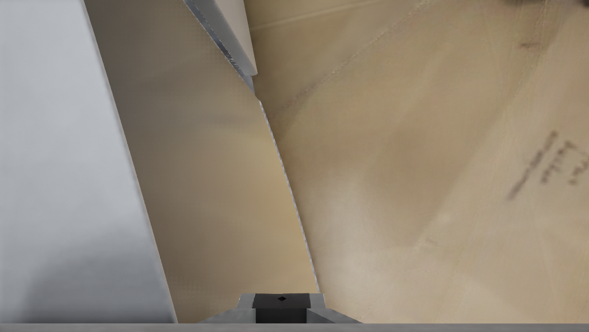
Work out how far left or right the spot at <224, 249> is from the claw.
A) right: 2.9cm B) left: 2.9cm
B)
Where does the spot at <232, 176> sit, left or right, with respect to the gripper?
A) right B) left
B)
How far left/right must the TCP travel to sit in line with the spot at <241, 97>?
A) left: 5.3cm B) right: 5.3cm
A)
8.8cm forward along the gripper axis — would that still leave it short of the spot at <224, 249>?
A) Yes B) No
B)
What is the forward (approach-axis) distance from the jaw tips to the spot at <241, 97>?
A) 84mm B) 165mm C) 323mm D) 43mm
C)
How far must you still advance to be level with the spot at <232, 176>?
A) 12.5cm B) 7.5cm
A)
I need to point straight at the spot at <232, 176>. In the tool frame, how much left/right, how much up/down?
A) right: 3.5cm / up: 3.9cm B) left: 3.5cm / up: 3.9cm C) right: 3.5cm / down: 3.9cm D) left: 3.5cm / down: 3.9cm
B)
